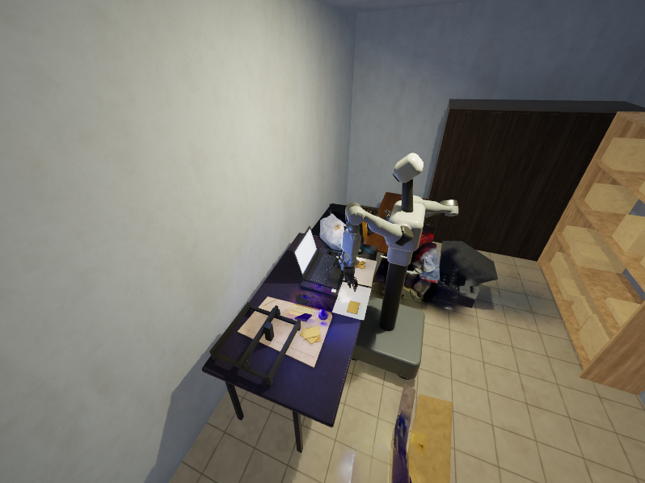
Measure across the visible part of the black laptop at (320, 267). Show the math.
Actual span ~ 43.0 cm
Edge pixels: (297, 243), (338, 285)
Span in the image = sqrt((338 - 297)**2 + (285 - 243)**2) = 59 px
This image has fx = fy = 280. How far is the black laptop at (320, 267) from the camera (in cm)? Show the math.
Distance from the camera = focal length * actual span / span in the image = 280 * 43.0 / 59 = 204.1 cm
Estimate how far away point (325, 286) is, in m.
2.019
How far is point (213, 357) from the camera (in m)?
1.577
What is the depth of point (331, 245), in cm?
242.2
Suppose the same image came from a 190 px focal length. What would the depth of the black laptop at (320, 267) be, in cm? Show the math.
Distance from the camera = focal length * actual span / span in the image = 190 * 43.0 / 59 = 138.5 cm
